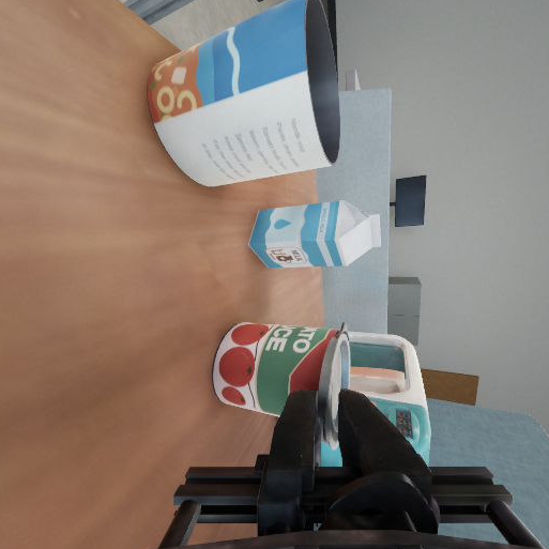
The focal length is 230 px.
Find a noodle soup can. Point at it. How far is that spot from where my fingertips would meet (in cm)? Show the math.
Where the fingertips would meet: at (326, 413), depth ≈ 11.1 cm
Noodle soup can: at (235, 90), depth ≈ 9.4 cm
Ahead = object depth − fingertip depth = 9.4 − 11.1 = -1.7 cm
Right of the fingertips ≈ -3.9 cm
Down from the fingertips ≈ -14.2 cm
Distance = √(ahead² + right² + down²) = √((-1.7)² + (-3.9)² + (-14.2)²) = 14.8 cm
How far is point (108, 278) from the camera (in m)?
0.096
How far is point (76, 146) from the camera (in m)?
0.086
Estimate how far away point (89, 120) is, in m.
0.089
